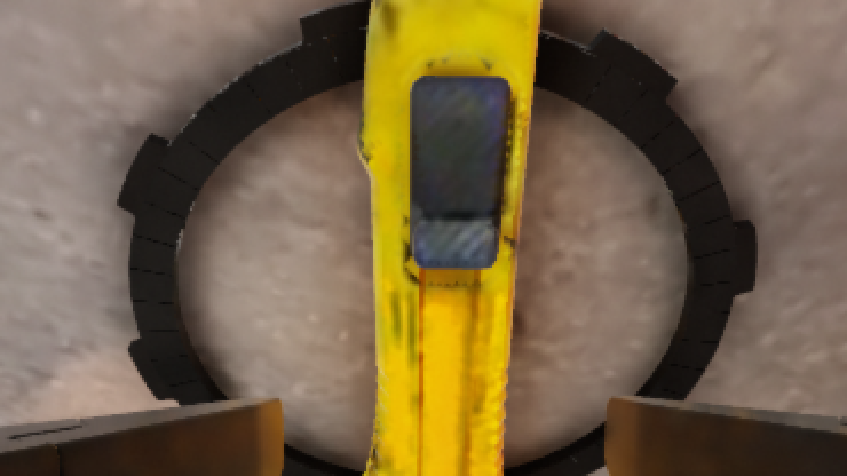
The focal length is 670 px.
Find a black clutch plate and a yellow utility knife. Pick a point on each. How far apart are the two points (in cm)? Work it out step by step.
Black clutch plate: at (147, 184), depth ≈ 11.4 cm
Yellow utility knife: at (465, 241), depth ≈ 10.0 cm
Gap in the image plane ≈ 5.4 cm
Depth gap = 11.4 - 10.0 = 1.4 cm
Distance = √(gap in the image plane² + depth gap²) = √(5.4² + 1.4²) = 5.6 cm
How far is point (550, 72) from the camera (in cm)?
10.4
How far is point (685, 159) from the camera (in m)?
0.113
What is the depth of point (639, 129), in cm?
10.9
